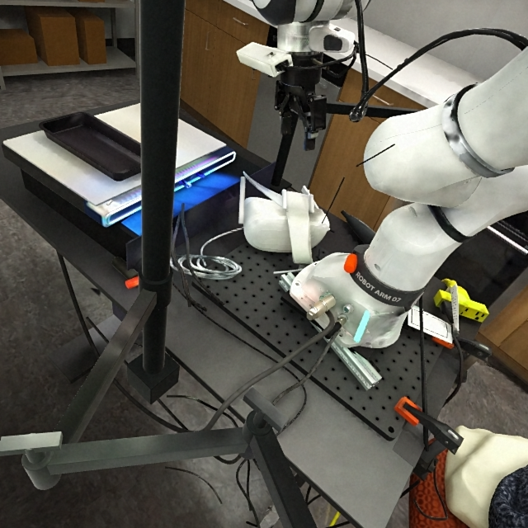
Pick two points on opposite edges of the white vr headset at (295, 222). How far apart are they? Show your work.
Physical span ~ 19.9 cm
Edge pixels: (239, 210), (327, 230)
Span in pixels = sqrt((327 - 239)**2 + (230 - 210)**2) = 90 px
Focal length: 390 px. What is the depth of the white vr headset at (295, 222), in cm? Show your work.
Depth = focal length * physical span / span in pixels = 390 * 19.9 / 90 = 86.2 cm
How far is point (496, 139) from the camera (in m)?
0.402
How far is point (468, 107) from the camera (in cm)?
42.3
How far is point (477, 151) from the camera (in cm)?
42.2
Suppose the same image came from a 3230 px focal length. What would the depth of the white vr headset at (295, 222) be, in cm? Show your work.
Depth = focal length * physical span / span in pixels = 3230 * 19.9 / 90 = 714.2 cm
